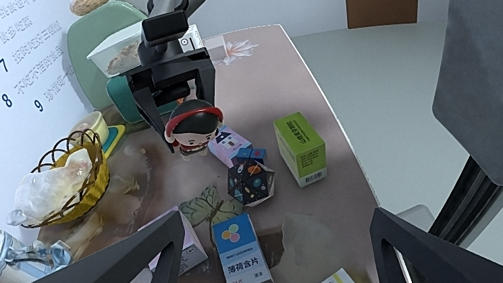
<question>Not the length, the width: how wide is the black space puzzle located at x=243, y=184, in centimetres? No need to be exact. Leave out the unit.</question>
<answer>6</answer>
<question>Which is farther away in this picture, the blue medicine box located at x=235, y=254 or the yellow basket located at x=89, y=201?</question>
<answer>yellow basket</answer>
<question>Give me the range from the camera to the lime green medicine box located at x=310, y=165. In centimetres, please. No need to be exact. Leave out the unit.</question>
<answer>36</answer>
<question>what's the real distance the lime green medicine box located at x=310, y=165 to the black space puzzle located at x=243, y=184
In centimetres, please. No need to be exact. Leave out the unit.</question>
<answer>10</answer>
